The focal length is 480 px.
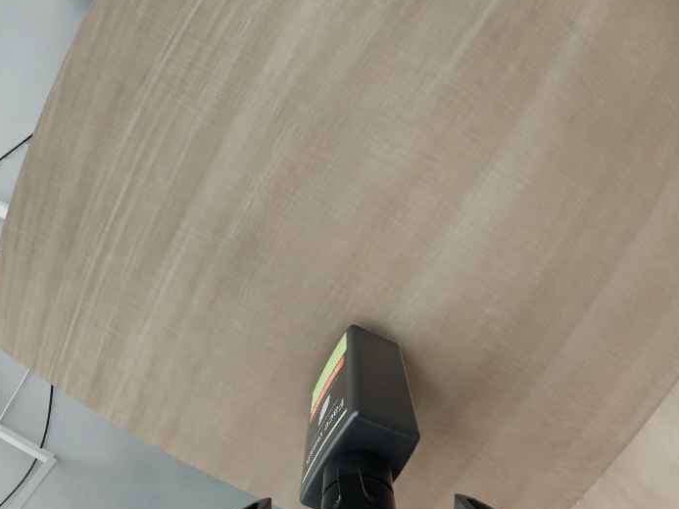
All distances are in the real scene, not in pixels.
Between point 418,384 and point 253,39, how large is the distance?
232mm

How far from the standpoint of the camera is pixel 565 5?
0.785 ft

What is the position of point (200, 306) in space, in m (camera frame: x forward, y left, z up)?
(0.289, 0.086, -0.032)

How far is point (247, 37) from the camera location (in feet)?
0.816

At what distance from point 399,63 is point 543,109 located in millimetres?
88

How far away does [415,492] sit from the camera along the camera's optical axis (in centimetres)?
32.5

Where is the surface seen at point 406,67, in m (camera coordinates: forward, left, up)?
(0.252, -0.036, 0.104)

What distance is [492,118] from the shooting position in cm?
25.8

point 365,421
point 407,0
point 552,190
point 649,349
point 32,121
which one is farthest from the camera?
point 32,121

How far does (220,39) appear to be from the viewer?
0.817 ft

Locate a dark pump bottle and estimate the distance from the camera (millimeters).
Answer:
(358,416), 192 millimeters

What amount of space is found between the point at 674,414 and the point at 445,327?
7.87 inches

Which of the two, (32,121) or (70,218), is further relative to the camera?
(32,121)

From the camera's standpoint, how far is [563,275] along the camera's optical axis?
281 mm

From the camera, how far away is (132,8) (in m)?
0.243

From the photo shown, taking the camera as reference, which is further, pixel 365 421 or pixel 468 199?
pixel 468 199

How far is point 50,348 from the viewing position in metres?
0.300

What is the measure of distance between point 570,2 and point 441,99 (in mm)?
104
